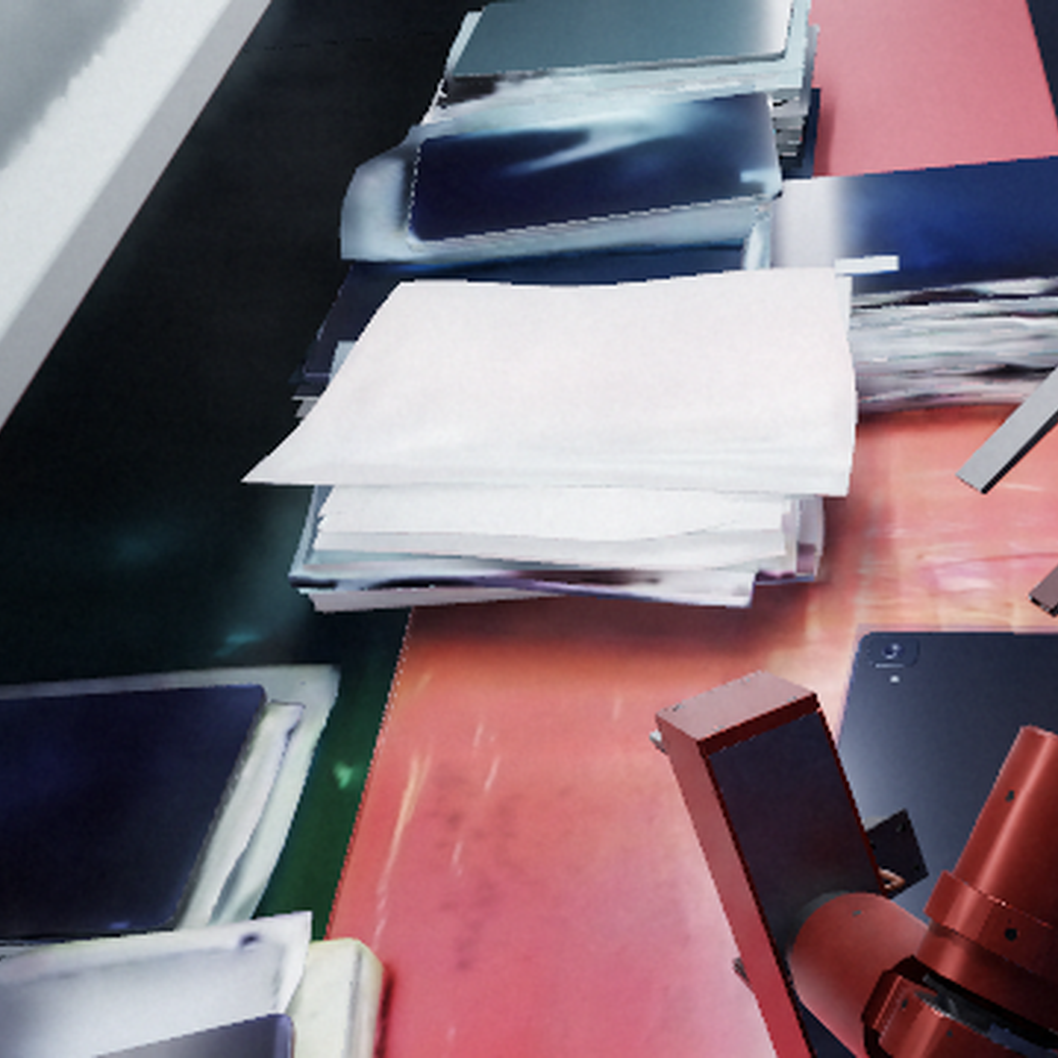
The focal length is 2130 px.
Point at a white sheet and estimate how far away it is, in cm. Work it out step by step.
Position in the image: (430, 506)
Edges: (343, 512), (742, 512)
Apparent size = 742 − 343 = 399 px
Physical size ≈ 22.2 cm
Depth = focal length × physical size ÷ apparent size = 2130 × 22.2 ÷ 399 = 118.5 cm
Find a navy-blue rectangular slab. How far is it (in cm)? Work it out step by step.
Position in the image: (697, 171)
Edges: (344, 199), (778, 158)
Apparent size = √((778 − 344)² + (199 − 158)²) = 436 px
Physical size ≈ 31.4 cm
Depth = focal length × physical size ÷ apparent size = 2130 × 31.4 ÷ 436 = 153.4 cm
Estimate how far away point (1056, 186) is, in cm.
144.6
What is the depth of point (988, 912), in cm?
54.9
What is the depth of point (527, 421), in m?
1.204
